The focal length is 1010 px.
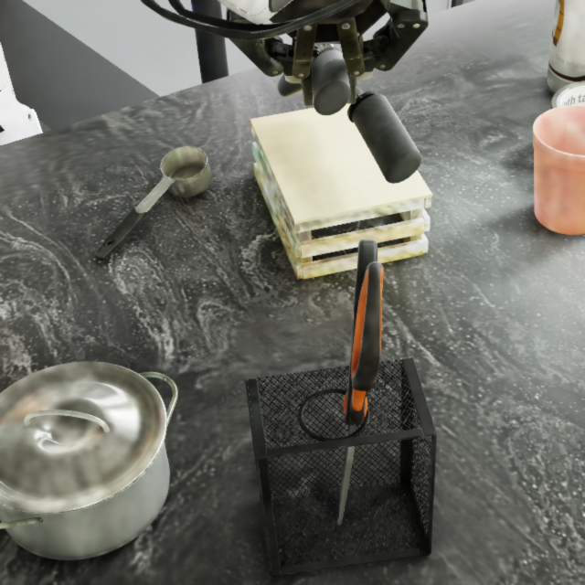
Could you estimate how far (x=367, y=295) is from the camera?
0.46 meters

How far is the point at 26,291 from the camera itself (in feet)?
2.66

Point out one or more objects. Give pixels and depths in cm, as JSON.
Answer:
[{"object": "orange handled scissors", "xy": [355, 398], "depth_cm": 51.4}, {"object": "small metal cup", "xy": [175, 170], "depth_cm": 91.7}, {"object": "grey pot", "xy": [48, 534], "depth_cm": 59.5}]

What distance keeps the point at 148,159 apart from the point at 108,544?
0.44m

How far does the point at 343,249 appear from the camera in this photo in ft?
2.72

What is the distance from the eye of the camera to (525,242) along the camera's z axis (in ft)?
2.69

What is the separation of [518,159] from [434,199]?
99mm

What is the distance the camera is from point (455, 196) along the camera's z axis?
87.5 centimetres

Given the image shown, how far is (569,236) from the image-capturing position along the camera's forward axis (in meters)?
0.82

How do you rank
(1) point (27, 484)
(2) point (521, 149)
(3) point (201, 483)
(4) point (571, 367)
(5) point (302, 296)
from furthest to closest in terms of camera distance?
(2) point (521, 149)
(5) point (302, 296)
(4) point (571, 367)
(3) point (201, 483)
(1) point (27, 484)

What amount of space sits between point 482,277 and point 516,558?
0.848 feet

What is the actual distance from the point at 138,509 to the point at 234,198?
1.166 feet

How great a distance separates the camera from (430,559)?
23.61 inches

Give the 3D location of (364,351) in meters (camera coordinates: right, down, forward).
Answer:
(0.033, 0.027, 0.466)

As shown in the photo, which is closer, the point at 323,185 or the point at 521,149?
the point at 323,185

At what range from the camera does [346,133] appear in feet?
2.79

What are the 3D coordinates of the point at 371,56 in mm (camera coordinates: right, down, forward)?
(55, -165, 707)
